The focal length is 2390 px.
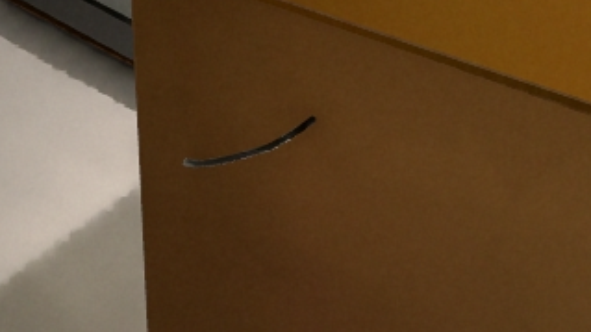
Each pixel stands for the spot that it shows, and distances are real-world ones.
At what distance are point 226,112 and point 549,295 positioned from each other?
11.51 inches

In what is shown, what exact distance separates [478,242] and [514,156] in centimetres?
8.6

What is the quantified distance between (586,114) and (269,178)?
0.308 meters

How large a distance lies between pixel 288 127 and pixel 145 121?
0.475 feet

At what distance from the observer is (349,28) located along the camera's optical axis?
1697 millimetres

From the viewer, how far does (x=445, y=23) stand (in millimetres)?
1488

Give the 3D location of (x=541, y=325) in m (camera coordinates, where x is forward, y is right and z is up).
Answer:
(1.717, 0.178, -0.115)

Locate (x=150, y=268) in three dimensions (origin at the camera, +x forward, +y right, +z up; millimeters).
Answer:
(1951, -118, -83)

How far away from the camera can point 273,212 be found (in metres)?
1.834

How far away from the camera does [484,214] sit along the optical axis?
5.585ft

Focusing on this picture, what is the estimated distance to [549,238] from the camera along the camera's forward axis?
5.496 feet

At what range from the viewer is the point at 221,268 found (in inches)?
74.76

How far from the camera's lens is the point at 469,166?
169.0 cm

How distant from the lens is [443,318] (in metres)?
1.774

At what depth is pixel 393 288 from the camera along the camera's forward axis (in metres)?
1.792

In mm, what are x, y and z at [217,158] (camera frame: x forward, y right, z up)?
(1757, -57, 5)

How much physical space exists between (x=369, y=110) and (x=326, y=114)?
41mm

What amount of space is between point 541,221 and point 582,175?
0.058 m
